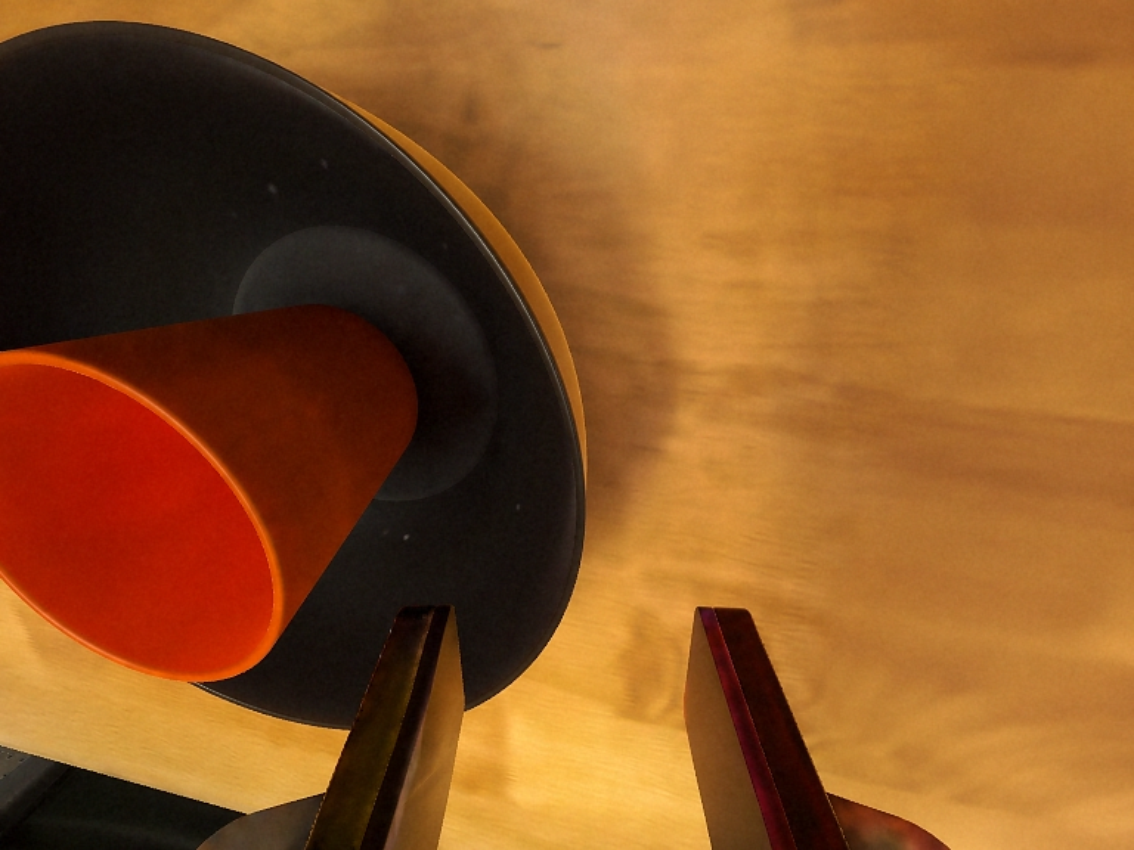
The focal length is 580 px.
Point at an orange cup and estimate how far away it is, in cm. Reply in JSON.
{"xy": [211, 453], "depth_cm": 10.0}
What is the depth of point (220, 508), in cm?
16.8
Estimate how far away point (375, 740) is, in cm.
6.0
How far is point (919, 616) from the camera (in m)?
0.185
